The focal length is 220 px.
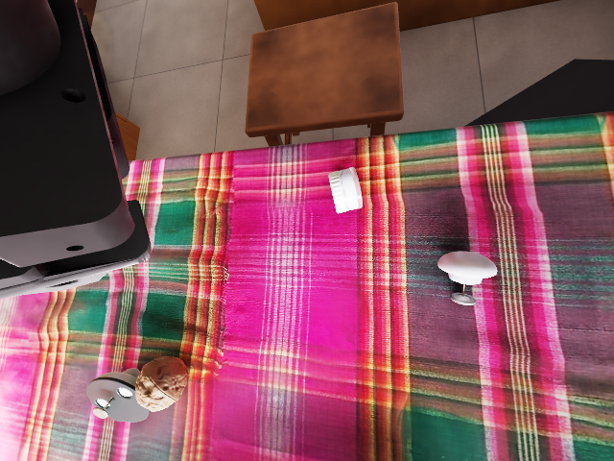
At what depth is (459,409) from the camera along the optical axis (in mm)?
130

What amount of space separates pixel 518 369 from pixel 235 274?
0.19 metres

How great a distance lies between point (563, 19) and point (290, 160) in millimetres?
1462

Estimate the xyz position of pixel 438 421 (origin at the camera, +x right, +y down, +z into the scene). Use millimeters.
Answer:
(77, 112, 130)

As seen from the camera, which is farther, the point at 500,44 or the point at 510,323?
the point at 500,44

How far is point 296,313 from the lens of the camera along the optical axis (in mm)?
155

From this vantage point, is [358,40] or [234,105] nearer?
[358,40]

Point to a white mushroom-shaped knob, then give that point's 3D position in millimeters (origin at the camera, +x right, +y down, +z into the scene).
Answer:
[471, 272], at (85, 22, 117)

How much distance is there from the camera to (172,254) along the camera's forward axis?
0.586ft

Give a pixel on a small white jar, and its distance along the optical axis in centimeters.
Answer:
(351, 198), 13.6 centimeters

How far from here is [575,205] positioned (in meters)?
0.14

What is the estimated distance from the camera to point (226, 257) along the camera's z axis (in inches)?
6.71

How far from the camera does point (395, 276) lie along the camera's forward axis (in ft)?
0.48

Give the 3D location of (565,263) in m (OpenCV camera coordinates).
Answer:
(0.150, 0.019, 0.132)

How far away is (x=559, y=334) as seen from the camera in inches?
5.00

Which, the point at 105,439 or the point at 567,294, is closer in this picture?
the point at 567,294

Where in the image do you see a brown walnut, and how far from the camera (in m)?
(157, 377), 0.137 m

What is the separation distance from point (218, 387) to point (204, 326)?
1.74 inches

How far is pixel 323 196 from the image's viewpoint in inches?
6.51

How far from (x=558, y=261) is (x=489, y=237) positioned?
0.04 metres
